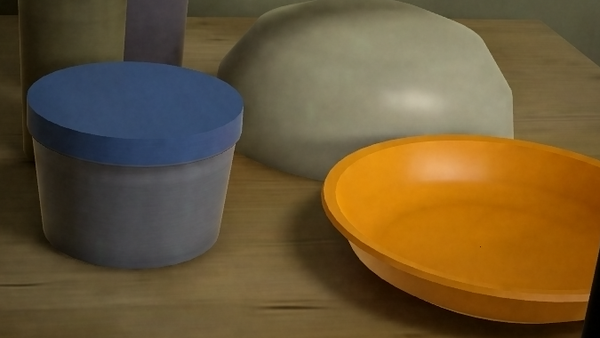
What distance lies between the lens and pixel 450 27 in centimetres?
80.3

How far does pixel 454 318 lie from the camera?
2.017ft

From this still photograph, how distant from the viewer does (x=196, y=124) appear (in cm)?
61.9

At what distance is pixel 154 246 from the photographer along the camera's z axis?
24.74 inches

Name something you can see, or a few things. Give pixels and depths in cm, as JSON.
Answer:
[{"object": "orange bowl", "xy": [391, 200], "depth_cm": 70.5}, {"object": "tub", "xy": [138, 205], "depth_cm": 61.5}]

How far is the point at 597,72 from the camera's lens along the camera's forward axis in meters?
0.960

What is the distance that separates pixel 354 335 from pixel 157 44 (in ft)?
0.941

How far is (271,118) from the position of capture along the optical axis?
2.465 feet

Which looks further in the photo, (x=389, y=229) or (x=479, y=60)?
(x=479, y=60)

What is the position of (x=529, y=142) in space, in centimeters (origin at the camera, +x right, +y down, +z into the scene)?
(12.6, -1.4, 73.6)

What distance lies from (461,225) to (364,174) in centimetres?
5.7

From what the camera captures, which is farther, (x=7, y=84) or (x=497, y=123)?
(x=7, y=84)

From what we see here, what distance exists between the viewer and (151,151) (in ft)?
1.970

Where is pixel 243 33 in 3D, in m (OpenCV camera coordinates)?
(-0.042, -0.100, 0.978)

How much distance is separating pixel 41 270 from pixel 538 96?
0.408 m

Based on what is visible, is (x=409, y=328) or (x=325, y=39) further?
(x=325, y=39)

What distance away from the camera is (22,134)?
30.38 inches

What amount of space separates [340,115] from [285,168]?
0.146ft
